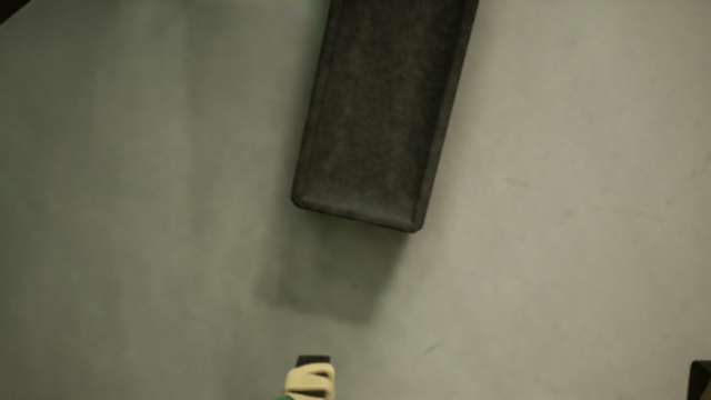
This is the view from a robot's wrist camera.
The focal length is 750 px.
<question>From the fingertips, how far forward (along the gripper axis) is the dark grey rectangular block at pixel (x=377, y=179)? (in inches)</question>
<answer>4.1 in</answer>
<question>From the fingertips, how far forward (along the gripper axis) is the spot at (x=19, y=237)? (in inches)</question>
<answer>5.5 in</answer>
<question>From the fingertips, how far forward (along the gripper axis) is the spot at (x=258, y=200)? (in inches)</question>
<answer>5.4 in</answer>
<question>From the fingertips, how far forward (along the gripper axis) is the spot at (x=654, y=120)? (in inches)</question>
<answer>5.2 in</answer>
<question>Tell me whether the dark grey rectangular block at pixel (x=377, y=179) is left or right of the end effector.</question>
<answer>left</answer>
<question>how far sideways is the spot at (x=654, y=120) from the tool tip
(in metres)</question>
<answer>right: 0.081 m</answer>
